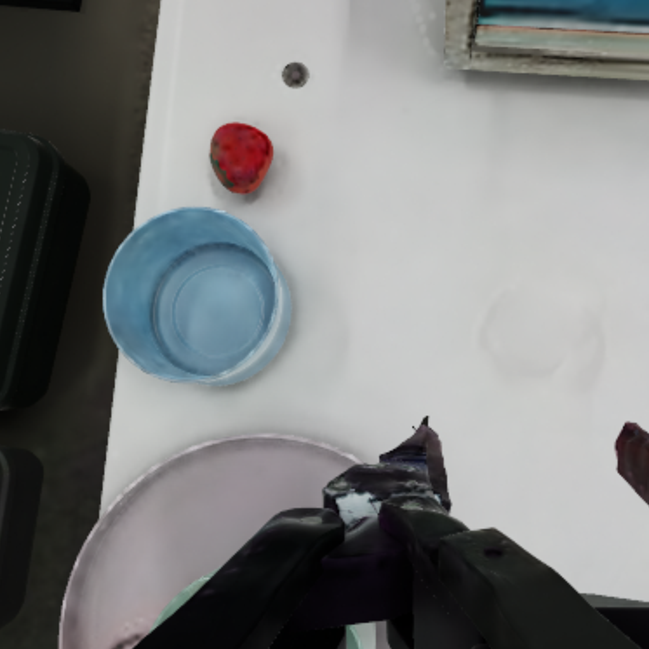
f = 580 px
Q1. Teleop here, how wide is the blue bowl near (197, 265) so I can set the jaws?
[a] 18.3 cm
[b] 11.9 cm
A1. [b] 11.9 cm

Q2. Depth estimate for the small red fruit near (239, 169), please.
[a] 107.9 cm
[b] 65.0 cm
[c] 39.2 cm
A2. [c] 39.2 cm

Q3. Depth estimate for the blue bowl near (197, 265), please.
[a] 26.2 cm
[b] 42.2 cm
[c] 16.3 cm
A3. [b] 42.2 cm

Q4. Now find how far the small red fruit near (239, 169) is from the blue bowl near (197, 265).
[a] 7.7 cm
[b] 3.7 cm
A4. [a] 7.7 cm

